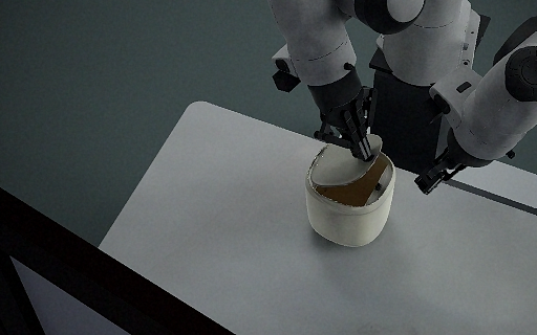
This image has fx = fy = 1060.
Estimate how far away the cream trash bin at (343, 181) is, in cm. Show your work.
True span ≈ 13.8 cm
Edges: (306, 190), (393, 190)
Span in the image = 393 - 306 = 87 px
Depth = focal length × true span / span in the image = 1060 × 13.8 / 87 = 168.1 cm
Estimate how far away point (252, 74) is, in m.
3.034
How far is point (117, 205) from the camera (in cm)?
278.8
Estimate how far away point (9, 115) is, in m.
2.976
